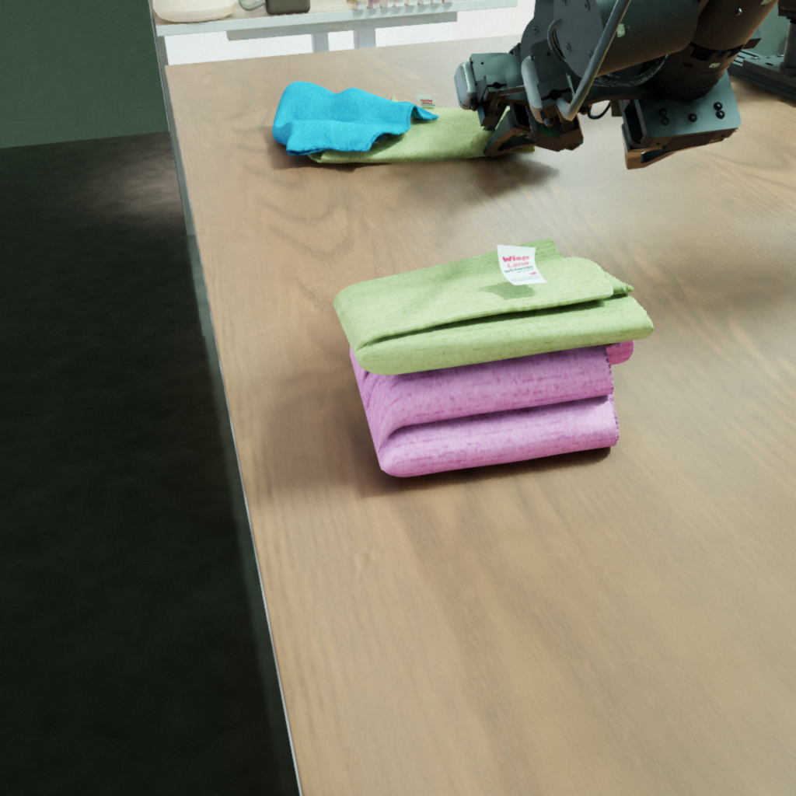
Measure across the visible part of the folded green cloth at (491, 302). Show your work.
True span ≈ 15.3 cm
Edge pixels: (342, 325), (626, 283)
Apparent span = √((626 - 342)² + (325 - 283)²) = 287 px
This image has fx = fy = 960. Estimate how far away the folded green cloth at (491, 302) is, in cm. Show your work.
Depth = focal length · true span / apparent span = 960 · 15.3 / 287 = 51.2 cm
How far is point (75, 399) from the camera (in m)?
2.104
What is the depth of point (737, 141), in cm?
103.2
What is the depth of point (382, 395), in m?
0.497
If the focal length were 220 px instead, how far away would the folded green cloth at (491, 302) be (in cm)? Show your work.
Depth = focal length · true span / apparent span = 220 · 15.3 / 287 = 11.7 cm
